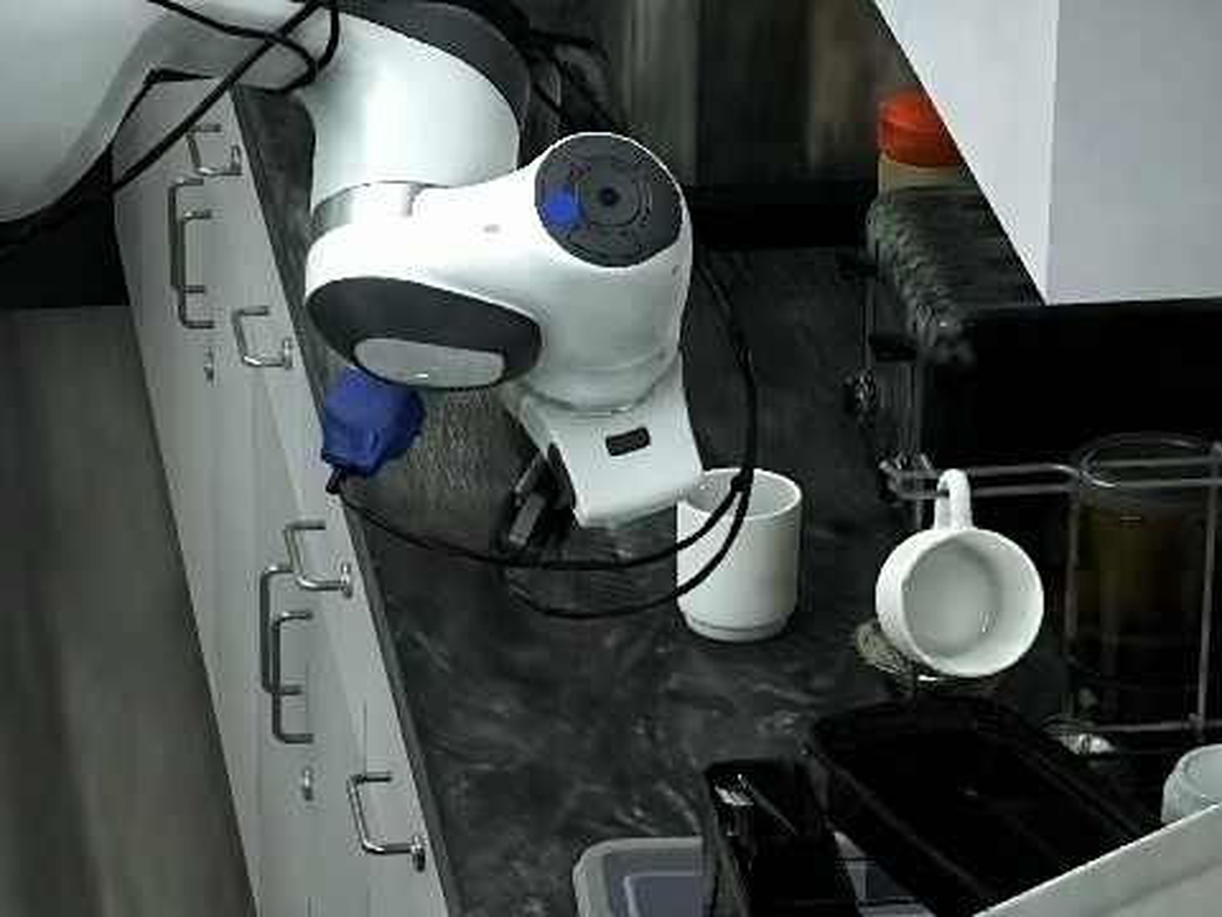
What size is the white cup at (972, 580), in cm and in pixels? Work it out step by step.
Physical size ≈ 8.0 cm
Edges: (920, 662), (1002, 535)
Apparent size = √((1002 − 920)² + (662 − 535)²) = 151 px
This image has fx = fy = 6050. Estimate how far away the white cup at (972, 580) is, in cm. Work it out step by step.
Distance from the camera = focal length × physical size ÷ apparent size = 6050 × 8.0 ÷ 151 = 320.5 cm
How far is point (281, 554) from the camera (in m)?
4.70
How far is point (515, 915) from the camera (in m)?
3.52
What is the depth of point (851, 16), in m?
4.46
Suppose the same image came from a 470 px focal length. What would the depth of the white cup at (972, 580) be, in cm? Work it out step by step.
Distance from the camera = focal length × physical size ÷ apparent size = 470 × 8.0 ÷ 151 = 24.9 cm
